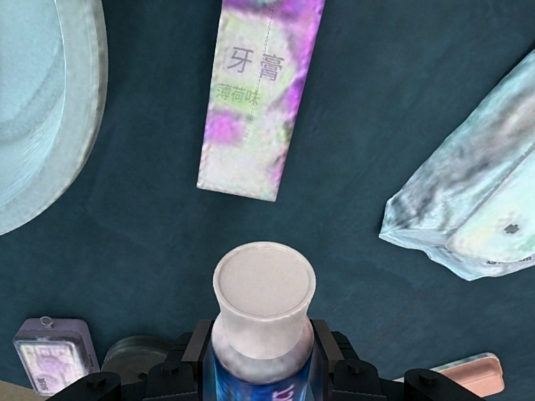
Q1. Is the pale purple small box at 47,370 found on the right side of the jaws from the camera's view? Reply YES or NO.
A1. NO

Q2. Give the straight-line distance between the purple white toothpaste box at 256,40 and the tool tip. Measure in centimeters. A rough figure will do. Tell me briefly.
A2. About 16 centimetres.

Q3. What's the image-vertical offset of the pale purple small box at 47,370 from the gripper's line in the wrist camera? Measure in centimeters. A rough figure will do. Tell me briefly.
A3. Shift 12 centimetres down to line up.

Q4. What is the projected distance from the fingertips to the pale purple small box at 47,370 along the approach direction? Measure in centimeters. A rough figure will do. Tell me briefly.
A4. Around 23 centimetres to go.

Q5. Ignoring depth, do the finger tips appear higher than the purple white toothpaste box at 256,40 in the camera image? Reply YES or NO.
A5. NO.

